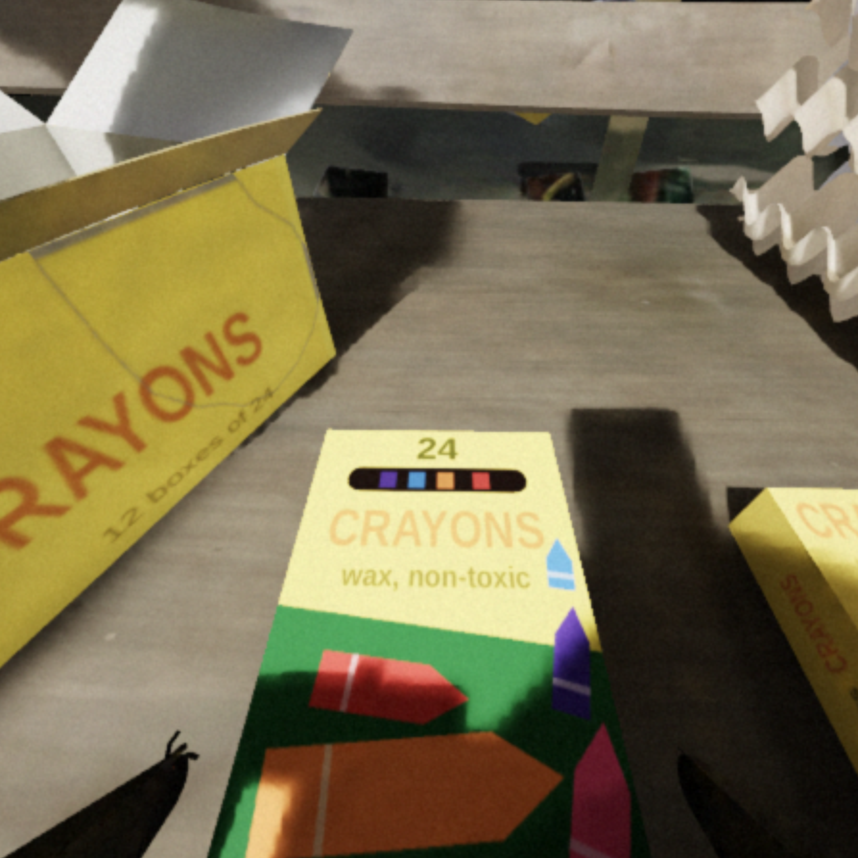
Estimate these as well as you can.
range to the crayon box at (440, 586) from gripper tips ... 28 mm
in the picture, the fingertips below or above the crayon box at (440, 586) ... below
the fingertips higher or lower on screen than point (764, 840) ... higher
